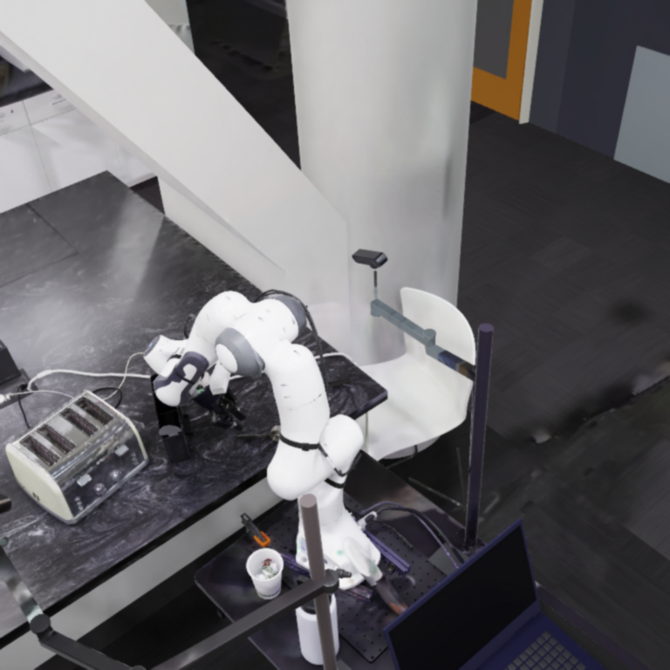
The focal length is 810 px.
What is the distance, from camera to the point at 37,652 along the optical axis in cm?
280.7

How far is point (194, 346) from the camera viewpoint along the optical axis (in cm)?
184.6

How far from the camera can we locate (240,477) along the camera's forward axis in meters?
2.20

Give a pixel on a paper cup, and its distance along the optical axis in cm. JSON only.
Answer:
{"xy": [271, 591], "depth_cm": 198.9}

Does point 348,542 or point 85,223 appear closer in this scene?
point 348,542

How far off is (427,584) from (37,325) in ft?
5.13

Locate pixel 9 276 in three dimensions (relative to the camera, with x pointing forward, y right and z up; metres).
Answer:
(2.941, -1.186, 0.211)

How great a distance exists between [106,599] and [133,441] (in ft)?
3.41

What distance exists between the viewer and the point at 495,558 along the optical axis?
1.71 metres

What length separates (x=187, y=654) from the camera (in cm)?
149.5

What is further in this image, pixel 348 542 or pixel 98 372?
pixel 98 372

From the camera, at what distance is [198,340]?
1.84 m

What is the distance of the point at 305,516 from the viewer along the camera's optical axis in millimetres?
1435

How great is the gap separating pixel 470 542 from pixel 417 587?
0.595 ft

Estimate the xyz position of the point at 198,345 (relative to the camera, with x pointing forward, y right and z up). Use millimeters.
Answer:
(1842, -311, -25)

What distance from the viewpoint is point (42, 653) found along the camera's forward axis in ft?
9.28

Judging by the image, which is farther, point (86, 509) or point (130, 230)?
point (130, 230)

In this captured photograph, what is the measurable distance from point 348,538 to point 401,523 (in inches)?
9.92
